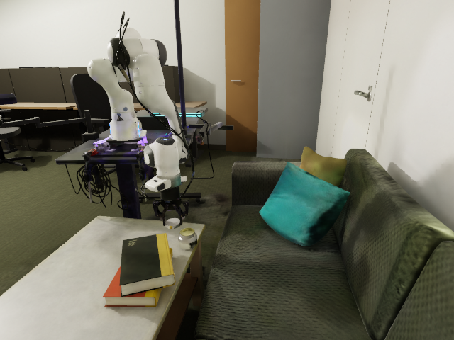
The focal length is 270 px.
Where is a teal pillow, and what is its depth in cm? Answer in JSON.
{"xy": [308, 208], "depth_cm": 112.7}
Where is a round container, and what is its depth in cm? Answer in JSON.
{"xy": [185, 240], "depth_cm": 108.2}
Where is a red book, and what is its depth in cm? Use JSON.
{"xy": [130, 302], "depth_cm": 83.0}
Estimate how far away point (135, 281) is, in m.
0.812
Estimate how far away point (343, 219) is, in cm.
113.6
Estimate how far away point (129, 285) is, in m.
0.815
